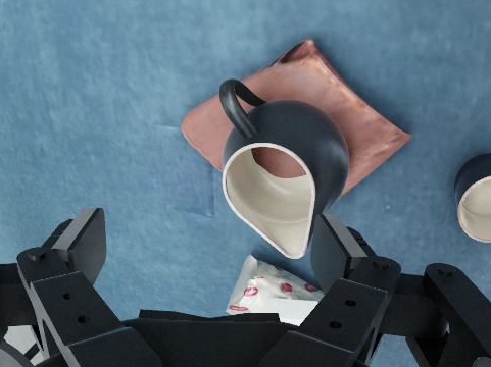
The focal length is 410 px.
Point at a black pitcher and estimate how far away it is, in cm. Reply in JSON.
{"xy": [265, 124], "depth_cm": 25.5}
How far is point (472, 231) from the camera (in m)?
0.259
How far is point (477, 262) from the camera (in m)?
0.302
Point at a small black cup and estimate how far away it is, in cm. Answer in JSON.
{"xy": [490, 213], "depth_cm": 27.5}
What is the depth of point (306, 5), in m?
0.283
